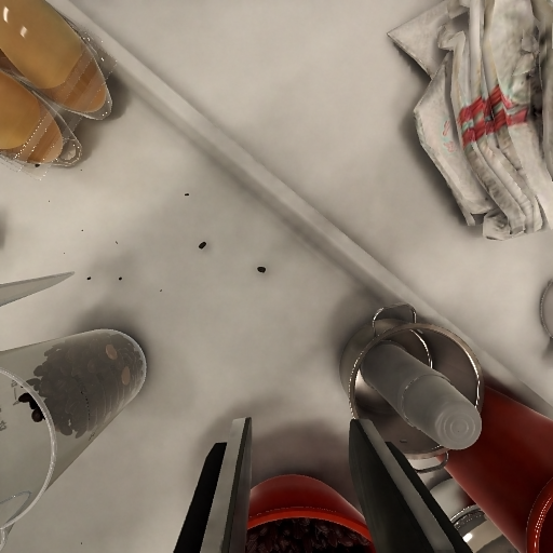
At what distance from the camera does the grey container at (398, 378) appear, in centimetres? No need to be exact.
Measured from the camera, the grey container at (398, 378) is 13 centimetres away.
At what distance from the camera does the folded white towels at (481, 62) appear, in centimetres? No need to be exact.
Measured from the camera, the folded white towels at (481, 62) is 13 centimetres away.
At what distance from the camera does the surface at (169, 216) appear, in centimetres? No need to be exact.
Measured from the camera, the surface at (169, 216) is 17 centimetres away.
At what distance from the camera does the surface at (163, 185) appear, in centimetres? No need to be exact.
Measured from the camera, the surface at (163, 185) is 17 centimetres away.
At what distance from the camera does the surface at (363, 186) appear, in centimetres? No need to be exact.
Measured from the camera, the surface at (363, 186) is 18 centimetres away.
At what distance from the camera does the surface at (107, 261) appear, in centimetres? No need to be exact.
Measured from the camera, the surface at (107, 261) is 17 centimetres away.
